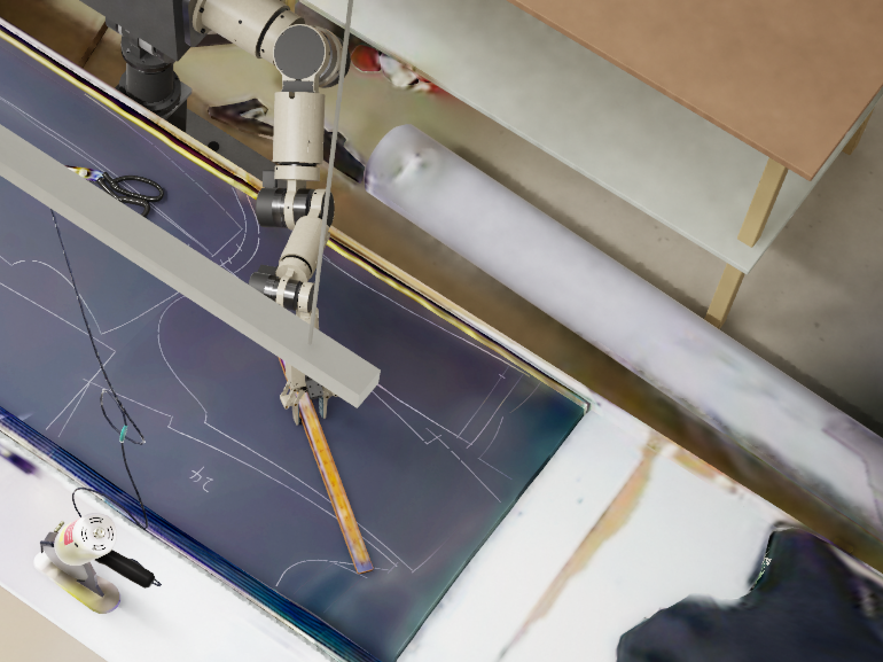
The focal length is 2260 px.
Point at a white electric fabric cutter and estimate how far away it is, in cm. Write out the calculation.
Position in the image: (96, 531)
Edges: (58, 524), (119, 602)
Size in the image = √((119 - 58)² + (602 - 524)²) = 99 px
Actual size ≈ 18.8 cm
Depth = focal length · actual size / size in the image = 2260 · 18.8 / 99 = 429.2 cm
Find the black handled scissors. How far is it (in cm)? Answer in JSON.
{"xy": [91, 173], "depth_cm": 466.4}
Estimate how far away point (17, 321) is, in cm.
448.3
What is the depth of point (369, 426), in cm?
444.6
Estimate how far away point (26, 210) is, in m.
4.614
